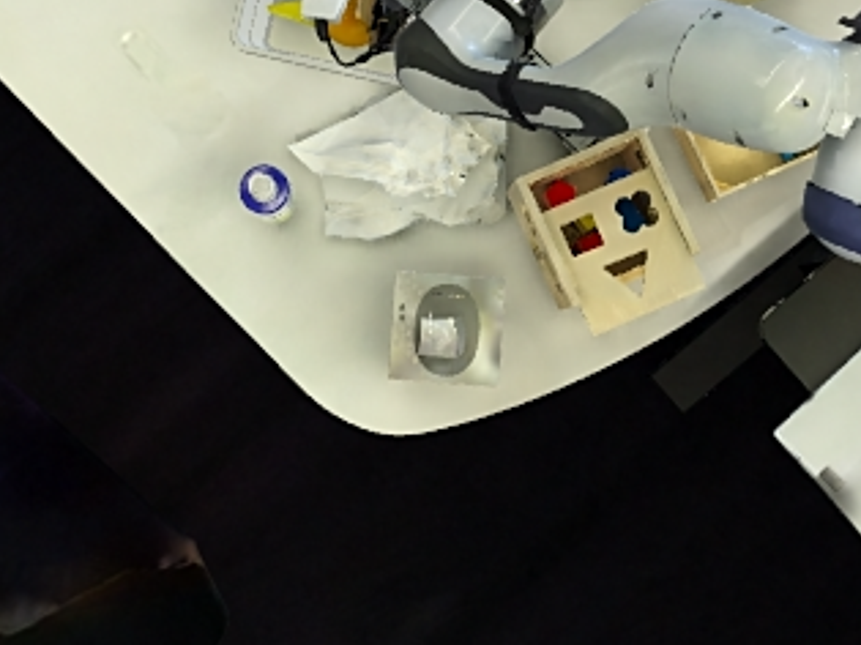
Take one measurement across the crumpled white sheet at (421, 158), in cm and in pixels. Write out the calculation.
True size ≈ 20.4 cm
Edges: (320, 173), (505, 147)
Size in the image = √((505 - 320)² + (173 - 147)²) = 187 px
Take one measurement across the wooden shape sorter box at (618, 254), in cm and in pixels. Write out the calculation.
True size ≈ 17.5 cm
Edges: (573, 153), (645, 313)
Size in the image = √((645 - 573)² + (313 - 153)²) = 175 px
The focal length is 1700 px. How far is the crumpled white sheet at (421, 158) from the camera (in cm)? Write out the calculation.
Distance = focal length × true size / size in the image = 1700 × 20.4 / 187 = 185.5 cm
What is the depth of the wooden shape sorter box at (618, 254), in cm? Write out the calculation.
Distance = focal length × true size / size in the image = 1700 × 17.5 / 175 = 170.0 cm
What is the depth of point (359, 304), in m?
1.842
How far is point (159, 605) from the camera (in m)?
2.005
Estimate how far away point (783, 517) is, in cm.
252.3
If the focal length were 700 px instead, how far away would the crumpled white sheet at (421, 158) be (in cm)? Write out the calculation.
Distance = focal length × true size / size in the image = 700 × 20.4 / 187 = 76.4 cm
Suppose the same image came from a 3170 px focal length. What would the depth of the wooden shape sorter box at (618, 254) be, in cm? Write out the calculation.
Distance = focal length × true size / size in the image = 3170 × 17.5 / 175 = 317.0 cm
